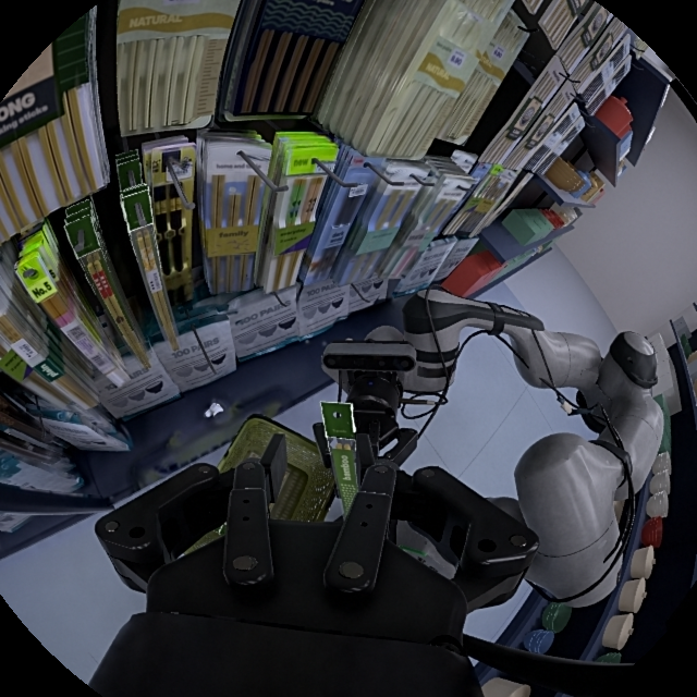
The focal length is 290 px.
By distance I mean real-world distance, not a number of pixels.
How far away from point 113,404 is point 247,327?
1.229 ft

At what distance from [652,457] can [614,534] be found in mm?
153

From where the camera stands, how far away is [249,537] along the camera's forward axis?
64 millimetres

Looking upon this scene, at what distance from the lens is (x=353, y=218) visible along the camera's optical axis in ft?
1.440

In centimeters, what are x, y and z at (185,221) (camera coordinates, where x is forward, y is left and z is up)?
(30.2, 20.2, 15.7)

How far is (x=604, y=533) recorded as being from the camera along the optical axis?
0.183 meters

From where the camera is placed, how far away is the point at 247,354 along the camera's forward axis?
800 millimetres

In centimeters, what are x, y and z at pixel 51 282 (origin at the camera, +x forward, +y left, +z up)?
(14.3, 23.5, 5.2)

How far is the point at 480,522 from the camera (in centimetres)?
7.3

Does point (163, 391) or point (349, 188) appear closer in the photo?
point (349, 188)

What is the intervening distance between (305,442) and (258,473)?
2.210 ft

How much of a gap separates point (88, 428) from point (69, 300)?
1.124 ft

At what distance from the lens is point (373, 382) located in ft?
1.311

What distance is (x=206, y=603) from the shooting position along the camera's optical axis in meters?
0.044

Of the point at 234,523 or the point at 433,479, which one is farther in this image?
the point at 433,479

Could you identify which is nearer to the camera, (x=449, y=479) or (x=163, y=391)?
(x=449, y=479)

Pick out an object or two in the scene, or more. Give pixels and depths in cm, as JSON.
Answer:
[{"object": "pale chopstick packs", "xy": [438, 41], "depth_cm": 17.3}, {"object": "family chopstick packs", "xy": [225, 164], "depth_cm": 27.0}]

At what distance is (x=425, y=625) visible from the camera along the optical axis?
0.042m
